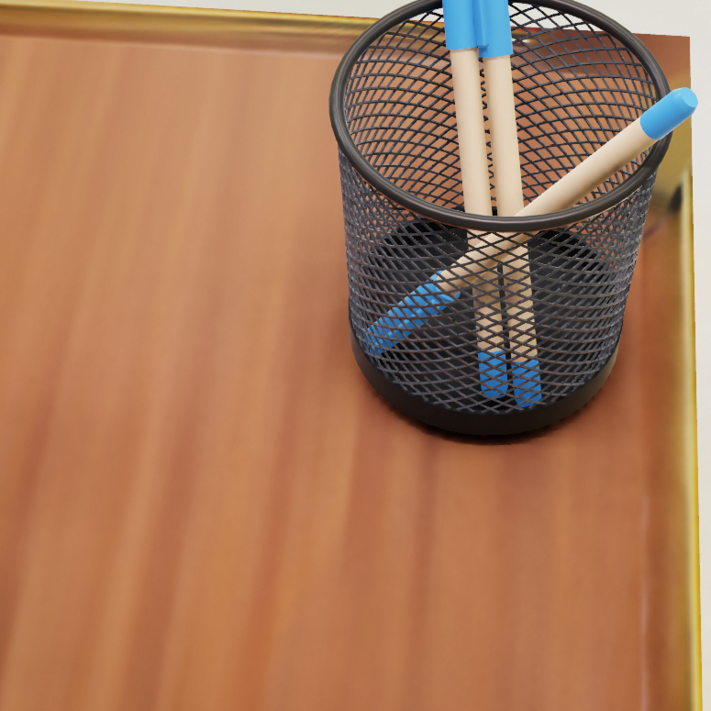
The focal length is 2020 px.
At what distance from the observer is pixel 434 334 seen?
24.11 inches

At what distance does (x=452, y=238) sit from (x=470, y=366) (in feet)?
0.271

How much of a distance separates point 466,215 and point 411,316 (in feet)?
0.251

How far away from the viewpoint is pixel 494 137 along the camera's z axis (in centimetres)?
57.0

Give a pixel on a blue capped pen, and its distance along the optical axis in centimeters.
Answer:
(488, 8), 56.0 centimeters

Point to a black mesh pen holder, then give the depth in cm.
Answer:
(444, 383), 60.0 cm

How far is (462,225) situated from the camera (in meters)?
0.514

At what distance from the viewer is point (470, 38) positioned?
22.12 inches

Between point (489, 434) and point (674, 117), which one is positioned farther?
point (489, 434)

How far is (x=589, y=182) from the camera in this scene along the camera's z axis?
0.532 metres

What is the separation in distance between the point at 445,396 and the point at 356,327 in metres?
0.033

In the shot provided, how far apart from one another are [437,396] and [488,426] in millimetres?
18

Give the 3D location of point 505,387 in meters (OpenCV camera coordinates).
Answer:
(0.044, 0.009, 0.591)

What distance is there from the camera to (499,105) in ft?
1.861

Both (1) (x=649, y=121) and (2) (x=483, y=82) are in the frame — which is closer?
(1) (x=649, y=121)

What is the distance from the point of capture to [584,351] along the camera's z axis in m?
0.574

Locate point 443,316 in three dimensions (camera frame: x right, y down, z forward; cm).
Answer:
(2.4, -1.1, 55.0)

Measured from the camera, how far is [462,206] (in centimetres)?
63.2

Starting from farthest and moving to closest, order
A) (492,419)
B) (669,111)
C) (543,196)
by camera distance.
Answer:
(492,419), (543,196), (669,111)
